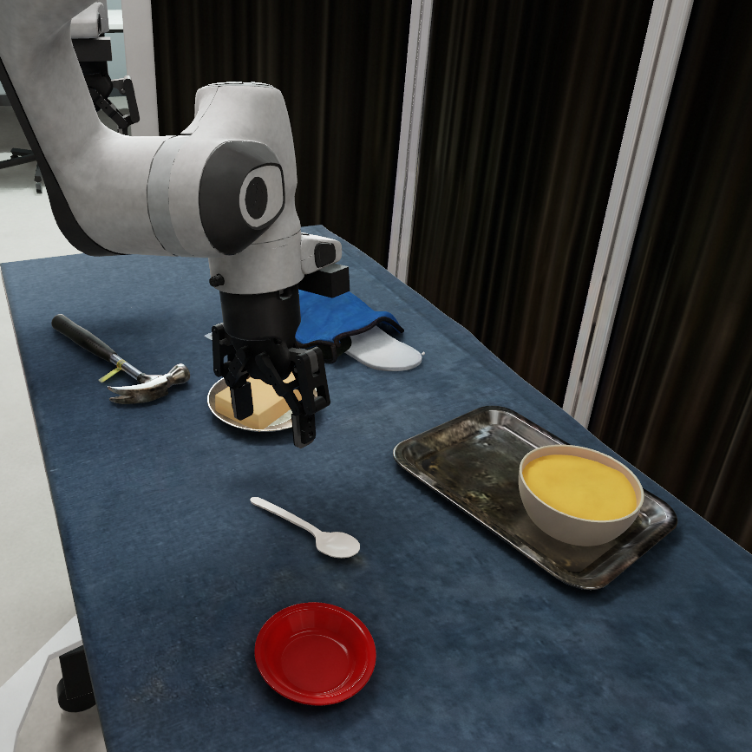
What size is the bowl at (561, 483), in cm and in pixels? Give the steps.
Actual size ≈ 11.5 cm
Edge pixels: (518, 471), (635, 518)
Apparent size = sqrt((635 - 518)^2 + (518 - 471)^2) = 126 px
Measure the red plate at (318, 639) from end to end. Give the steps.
Actual size ≈ 9.6 cm
Edge pixels: (255, 653), (375, 653)
Apparent size = 375 - 255 = 120 px
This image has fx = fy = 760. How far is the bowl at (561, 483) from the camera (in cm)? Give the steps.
Distance from the camera = focal length * actual size / apparent size = 760 * 11.5 / 126 = 69.4 cm
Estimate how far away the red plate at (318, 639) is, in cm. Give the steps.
Distance from the camera = focal length * actual size / apparent size = 760 * 9.6 / 120 = 60.8 cm
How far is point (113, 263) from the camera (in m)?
1.325
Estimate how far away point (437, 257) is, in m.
1.405
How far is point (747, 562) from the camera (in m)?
0.730
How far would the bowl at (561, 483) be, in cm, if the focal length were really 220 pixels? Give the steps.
Distance from the camera = focal length * actual size / apparent size = 220 * 11.5 / 126 = 20.1 cm
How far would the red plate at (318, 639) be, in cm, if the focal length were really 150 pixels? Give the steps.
Distance from the camera = focal length * actual size / apparent size = 150 * 9.6 / 120 = 12.0 cm
